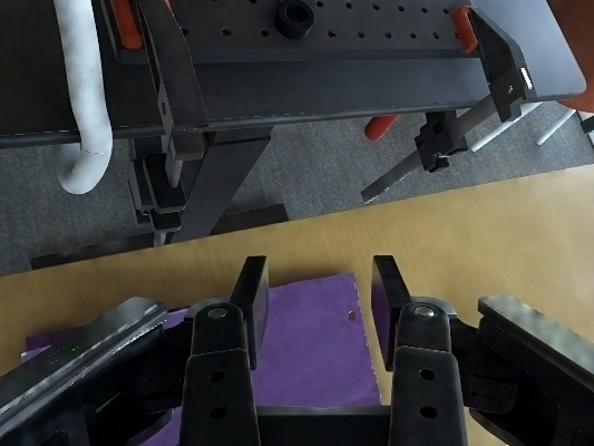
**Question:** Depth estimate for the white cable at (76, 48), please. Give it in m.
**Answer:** I'd say 0.190 metres.

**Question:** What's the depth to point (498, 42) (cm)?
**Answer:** 32.0 centimetres from the camera.

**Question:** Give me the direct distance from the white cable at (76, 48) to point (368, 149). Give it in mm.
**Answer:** Somewhere around 1247 millimetres.

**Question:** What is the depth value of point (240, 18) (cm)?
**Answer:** Looks like 25.8 centimetres.

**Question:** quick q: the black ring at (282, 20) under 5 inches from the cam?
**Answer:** No

